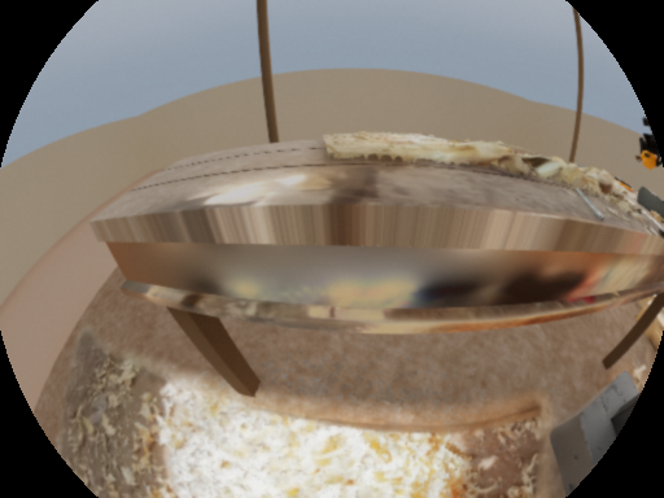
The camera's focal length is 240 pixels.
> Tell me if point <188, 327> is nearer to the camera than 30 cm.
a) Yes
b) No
b)
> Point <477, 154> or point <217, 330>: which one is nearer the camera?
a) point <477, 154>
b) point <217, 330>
a)
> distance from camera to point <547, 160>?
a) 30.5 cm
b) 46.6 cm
a)
